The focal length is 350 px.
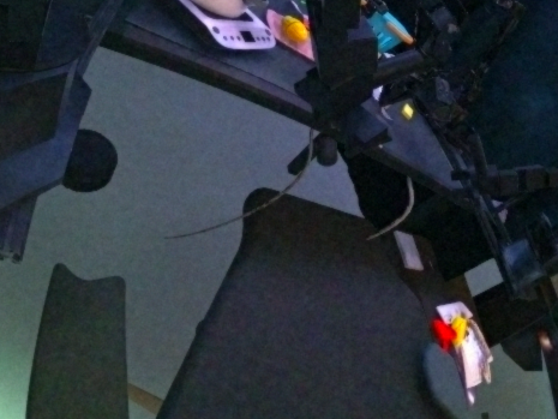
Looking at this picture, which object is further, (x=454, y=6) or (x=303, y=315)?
(x=454, y=6)

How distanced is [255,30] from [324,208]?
0.433 meters

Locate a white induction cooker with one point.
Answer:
[215,35]

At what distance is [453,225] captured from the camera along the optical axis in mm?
1063

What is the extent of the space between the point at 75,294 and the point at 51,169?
121 mm

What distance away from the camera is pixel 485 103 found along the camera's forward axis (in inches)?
40.78

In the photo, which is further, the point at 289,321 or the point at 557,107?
the point at 557,107

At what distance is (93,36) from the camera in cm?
29.9

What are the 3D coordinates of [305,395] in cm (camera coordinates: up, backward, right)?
(-28.8, -48.7, 4.1)

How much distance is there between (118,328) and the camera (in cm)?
26.5

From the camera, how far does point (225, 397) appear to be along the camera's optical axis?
16.47 inches

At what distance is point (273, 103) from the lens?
0.483m

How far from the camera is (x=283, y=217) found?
2.259ft

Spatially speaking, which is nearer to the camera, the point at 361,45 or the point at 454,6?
the point at 361,45

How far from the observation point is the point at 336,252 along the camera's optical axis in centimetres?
72.5

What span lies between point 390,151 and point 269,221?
0.862 feet

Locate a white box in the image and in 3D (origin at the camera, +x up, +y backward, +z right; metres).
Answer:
(406, 253), at (-0.124, -0.939, 0.361)

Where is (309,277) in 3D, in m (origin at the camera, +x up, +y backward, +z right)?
(-0.126, -0.635, 0.055)

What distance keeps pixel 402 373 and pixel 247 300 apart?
0.381 m
